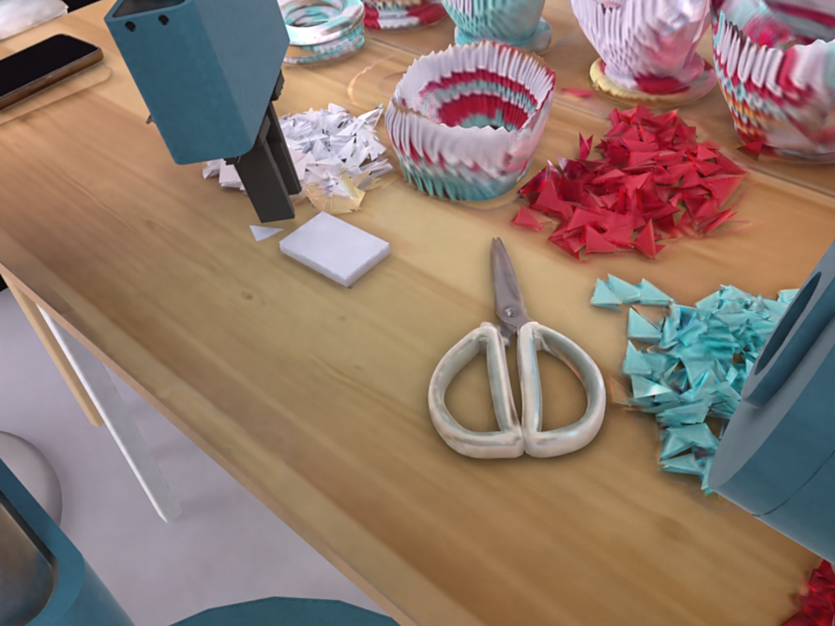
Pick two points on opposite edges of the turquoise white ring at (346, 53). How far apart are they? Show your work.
Real size ≈ 7.5 cm
Opposite edges: (291, 65), (365, 40)
Size in pixels = sqrt((365 - 291)^2 + (65 - 40)^2) = 78 px
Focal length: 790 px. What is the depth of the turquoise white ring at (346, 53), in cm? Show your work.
Distance from the camera = focal length * real size / size in pixels = 790 * 7.5 / 78 = 76.0 cm
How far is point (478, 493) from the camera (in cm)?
38.6
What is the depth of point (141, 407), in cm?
144.2
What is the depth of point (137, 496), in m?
1.302
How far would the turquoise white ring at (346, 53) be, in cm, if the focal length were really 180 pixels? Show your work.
Distance from the camera = focal length * real size / size in pixels = 180 * 7.5 / 78 = 17.3 cm
